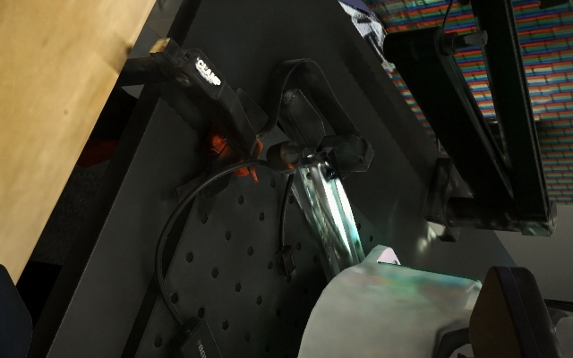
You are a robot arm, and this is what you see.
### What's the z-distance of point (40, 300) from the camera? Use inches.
18.1

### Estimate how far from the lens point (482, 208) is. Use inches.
25.7

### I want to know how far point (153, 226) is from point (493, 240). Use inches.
25.0

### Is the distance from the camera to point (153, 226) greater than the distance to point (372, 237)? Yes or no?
no

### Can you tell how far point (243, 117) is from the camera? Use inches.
14.5

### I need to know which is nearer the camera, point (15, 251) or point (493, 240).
point (15, 251)

